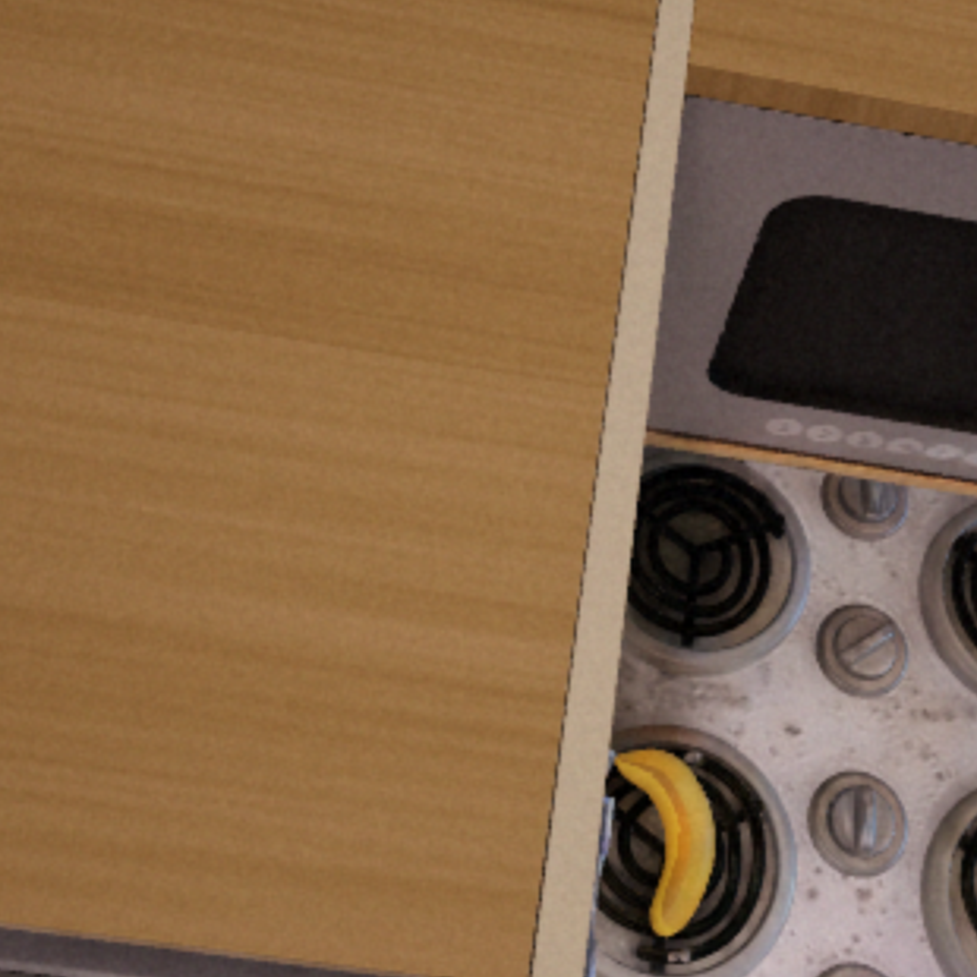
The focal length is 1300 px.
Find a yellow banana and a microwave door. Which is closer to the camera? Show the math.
Yellow banana: at (672, 808), depth ≈ 64.1 cm
Microwave door: at (912, 253), depth ≈ 41.3 cm
Compare the depths: 41.3 < 64.1
Closer: microwave door
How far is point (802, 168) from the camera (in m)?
0.372
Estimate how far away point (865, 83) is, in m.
0.343
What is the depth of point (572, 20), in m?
0.340
